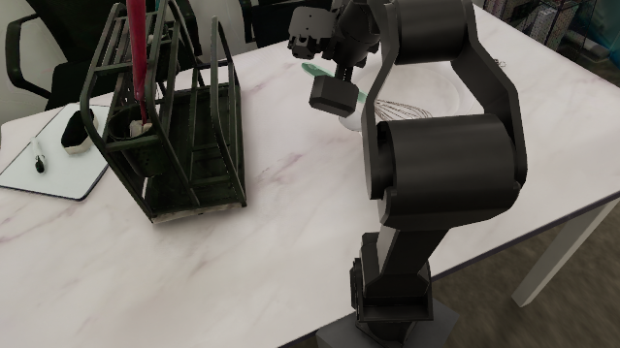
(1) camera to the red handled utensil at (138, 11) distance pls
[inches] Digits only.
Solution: 19.0
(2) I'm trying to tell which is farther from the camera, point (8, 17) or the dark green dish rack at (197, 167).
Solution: point (8, 17)
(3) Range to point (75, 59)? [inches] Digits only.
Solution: 58.7
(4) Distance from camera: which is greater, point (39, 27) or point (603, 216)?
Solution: point (39, 27)
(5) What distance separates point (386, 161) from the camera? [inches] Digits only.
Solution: 8.4
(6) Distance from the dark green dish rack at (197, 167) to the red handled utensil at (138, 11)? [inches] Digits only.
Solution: 12.8
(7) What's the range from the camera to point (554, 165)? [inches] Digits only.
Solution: 27.1
